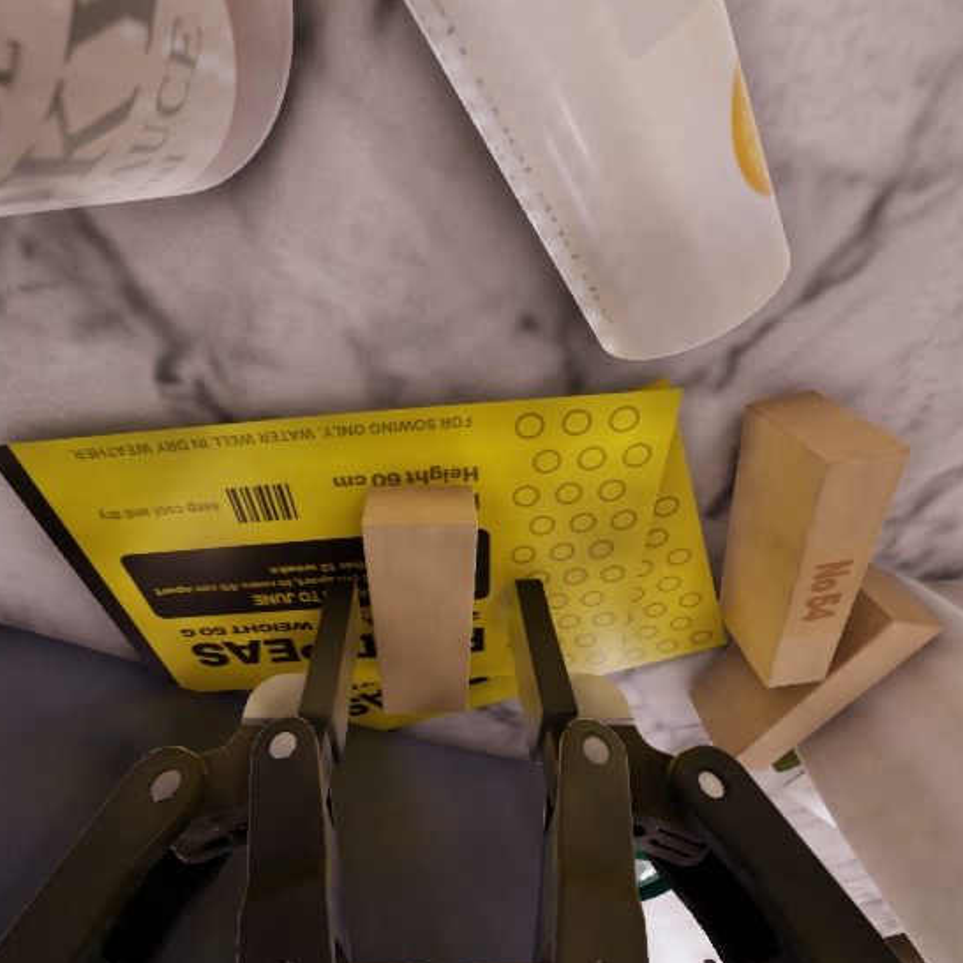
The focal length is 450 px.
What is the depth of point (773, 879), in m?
0.07
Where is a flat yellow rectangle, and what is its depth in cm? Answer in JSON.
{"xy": [656, 632], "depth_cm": 14.5}
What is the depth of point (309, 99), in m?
0.07
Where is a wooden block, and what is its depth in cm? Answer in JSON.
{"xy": [410, 642], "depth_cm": 11.9}
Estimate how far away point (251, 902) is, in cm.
6.3
